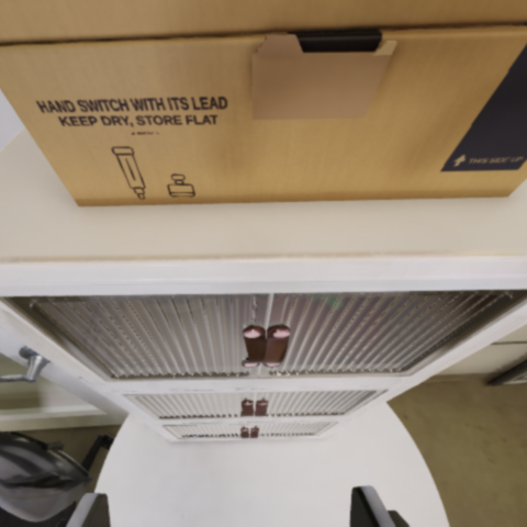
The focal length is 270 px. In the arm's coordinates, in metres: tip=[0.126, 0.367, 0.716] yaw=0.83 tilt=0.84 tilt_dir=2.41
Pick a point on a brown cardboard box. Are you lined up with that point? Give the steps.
Brown cardboard box: pixel (347, 121)
Going straight down, the gripper lands at: (238, 486)
Gap right in the picture ≈ 0.062 m
Gap up in the picture ≈ 0.150 m
Picture right, in the arm's axes = (cos(yaw), sin(yaw)) = (cos(0.83), sin(0.83)) = (0.675, 0.738)
Picture up, in the arm's axes = (-sin(yaw), cos(yaw)) = (-0.738, 0.675)
Move = gap right * picture right + gap up * picture up = 0.062 * (0.675, 0.738) + 0.150 * (-0.738, 0.675) = (-0.069, 0.147) m
New position = tip + move = (0.126, 0.367) + (-0.069, 0.147) = (0.057, 0.514) m
Length of the move = sqrt((-0.069)^2 + 0.147^2) = 0.162 m
Lined up (within 0.02 m)? 0.162 >= 0.02, so no
